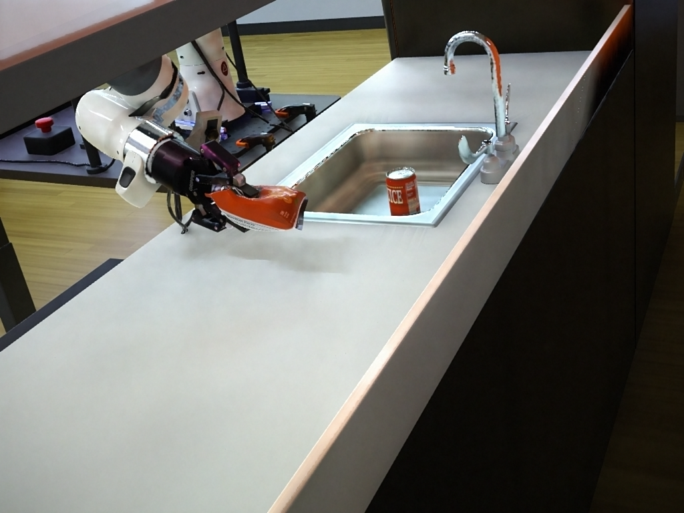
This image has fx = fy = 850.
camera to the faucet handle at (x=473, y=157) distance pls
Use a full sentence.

The distance from the camera to the faucet handle at (x=473, y=157) is 1.39 meters.

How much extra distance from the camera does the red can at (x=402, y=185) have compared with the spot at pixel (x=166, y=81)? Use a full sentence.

Relative to the spot at pixel (x=166, y=81), the red can at (x=402, y=185) is further back by 0.24 meters.

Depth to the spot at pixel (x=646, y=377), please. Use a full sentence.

In camera coordinates, the spot at pixel (x=646, y=377) has a depth of 2.31 meters.

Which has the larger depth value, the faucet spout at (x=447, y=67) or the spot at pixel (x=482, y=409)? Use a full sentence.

In this photo, of the faucet spout at (x=447, y=67) and the spot at pixel (x=482, y=409), the more distant one is the faucet spout at (x=447, y=67).

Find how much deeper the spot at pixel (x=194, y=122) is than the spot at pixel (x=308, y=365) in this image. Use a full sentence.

The difference in camera distance, the spot at pixel (x=194, y=122) minus the spot at pixel (x=308, y=365), is 0.96 meters.

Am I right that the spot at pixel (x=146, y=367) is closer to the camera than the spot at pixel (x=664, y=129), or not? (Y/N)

Y

